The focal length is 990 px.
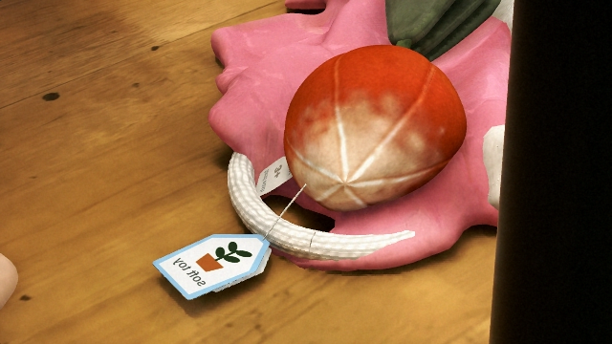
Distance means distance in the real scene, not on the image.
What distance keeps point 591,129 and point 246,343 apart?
0.260m

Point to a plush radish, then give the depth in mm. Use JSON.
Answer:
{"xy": [375, 140], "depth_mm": 414}

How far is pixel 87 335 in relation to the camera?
15.82 inches

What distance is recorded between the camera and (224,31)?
0.585 meters

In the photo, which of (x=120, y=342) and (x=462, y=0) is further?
(x=462, y=0)

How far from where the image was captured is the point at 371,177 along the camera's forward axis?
1.370ft

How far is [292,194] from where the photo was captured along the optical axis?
1.533ft

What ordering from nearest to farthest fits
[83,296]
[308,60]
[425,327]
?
[425,327]
[83,296]
[308,60]

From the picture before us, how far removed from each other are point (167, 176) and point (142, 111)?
7.0 cm

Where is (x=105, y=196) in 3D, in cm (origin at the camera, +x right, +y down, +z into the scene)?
(-9.8, 1.2, 48.4)

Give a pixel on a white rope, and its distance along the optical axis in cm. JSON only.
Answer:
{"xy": [335, 250], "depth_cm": 42.2}

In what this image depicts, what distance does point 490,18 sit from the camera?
1.686 ft

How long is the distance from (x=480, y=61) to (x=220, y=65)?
0.574ft

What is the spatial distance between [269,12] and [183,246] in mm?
247

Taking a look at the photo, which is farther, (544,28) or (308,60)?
(308,60)

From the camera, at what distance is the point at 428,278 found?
0.421 meters

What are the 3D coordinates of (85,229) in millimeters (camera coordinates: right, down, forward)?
(-103, 27, 462)

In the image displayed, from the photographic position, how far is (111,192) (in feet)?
1.596

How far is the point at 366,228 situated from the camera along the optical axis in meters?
0.428

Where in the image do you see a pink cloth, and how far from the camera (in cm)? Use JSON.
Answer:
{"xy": [483, 76], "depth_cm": 46.4}
